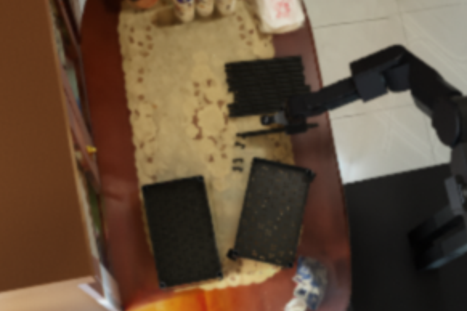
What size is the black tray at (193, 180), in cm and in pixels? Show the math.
True size ≈ 32.0 cm
Opposite edges: (172, 179), (191, 283)
Apparent size = sqrt((191 - 172)^2 + (283 - 179)^2) = 106 px
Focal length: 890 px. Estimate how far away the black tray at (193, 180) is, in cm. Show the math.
Depth = focal length * true size / apparent size = 890 * 32.0 / 106 = 268.7 cm
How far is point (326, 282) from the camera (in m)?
2.75
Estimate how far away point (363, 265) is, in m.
3.25
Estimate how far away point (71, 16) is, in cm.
272.8
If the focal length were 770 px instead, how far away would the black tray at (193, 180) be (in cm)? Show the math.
Depth = focal length * true size / apparent size = 770 * 32.0 / 106 = 232.5 cm
